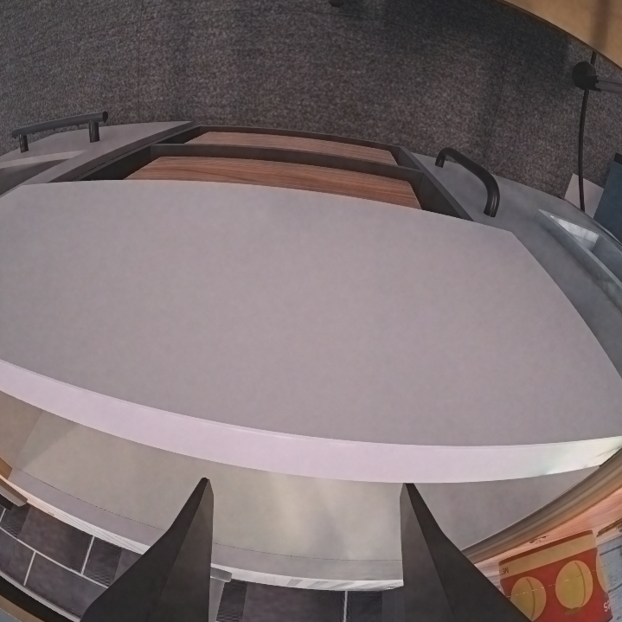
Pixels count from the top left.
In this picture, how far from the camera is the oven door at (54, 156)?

0.288 m

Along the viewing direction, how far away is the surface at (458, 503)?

0.161 m

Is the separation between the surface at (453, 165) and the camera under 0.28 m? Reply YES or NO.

NO

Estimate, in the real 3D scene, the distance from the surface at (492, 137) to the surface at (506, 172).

0.070 m

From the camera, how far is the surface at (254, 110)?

0.454 m

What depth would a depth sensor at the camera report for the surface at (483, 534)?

0.127 m

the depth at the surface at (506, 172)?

0.471 m

